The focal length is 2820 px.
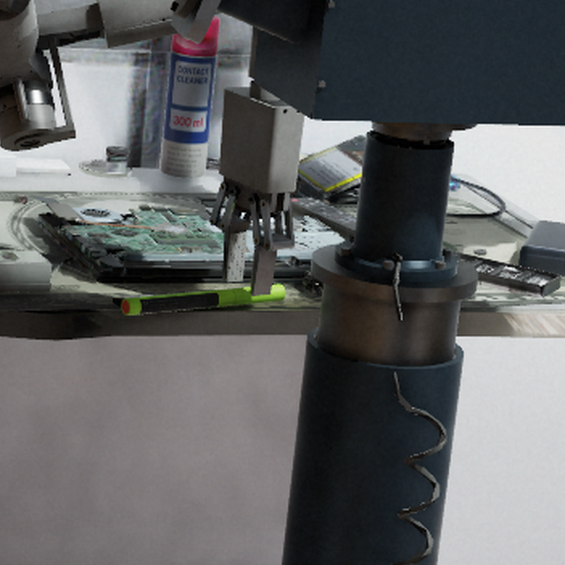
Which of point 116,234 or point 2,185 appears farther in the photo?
point 2,185

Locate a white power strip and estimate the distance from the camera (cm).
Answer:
(29, 266), 299.1 cm

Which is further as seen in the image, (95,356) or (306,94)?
(95,356)

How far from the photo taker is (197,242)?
3180 millimetres

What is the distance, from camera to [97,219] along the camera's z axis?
3.226m

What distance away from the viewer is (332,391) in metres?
2.702

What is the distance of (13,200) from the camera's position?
337.5cm

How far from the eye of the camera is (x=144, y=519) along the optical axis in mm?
3748

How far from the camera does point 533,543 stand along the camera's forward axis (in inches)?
155.88

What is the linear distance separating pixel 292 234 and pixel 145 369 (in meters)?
0.747

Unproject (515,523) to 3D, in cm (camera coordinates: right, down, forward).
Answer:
(32.6, 33.7, 394.1)

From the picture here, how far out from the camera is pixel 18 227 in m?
3.254

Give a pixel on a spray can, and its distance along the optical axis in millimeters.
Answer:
[189, 156], 3572 millimeters

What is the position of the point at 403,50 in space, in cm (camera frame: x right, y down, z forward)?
(11.0, -21.1, 257.8)

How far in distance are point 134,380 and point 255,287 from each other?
2.342 feet

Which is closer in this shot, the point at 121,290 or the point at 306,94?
the point at 306,94

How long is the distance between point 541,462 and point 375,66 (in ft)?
4.771

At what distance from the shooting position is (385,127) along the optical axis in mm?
2665

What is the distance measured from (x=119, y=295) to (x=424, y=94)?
21.68 inches
